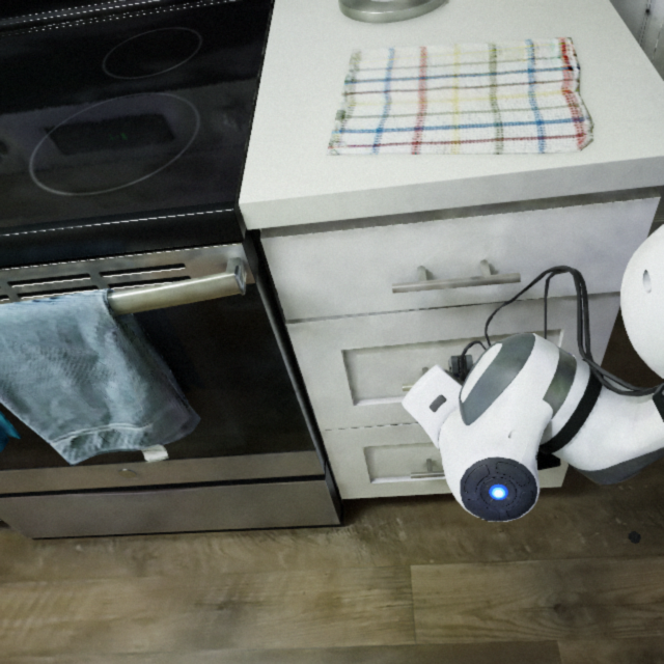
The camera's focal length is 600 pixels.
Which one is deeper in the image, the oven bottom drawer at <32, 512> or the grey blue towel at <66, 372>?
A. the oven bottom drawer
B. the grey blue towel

A. the oven bottom drawer

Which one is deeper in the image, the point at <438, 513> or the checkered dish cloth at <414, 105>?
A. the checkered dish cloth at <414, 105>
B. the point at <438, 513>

B. the point at <438, 513>

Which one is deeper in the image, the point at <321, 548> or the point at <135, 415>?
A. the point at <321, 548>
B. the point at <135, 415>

A. the point at <321, 548>

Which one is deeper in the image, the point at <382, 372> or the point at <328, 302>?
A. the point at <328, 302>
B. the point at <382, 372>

B. the point at <382, 372>

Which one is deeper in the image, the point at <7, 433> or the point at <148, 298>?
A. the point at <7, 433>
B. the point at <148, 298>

A. the point at <7, 433>

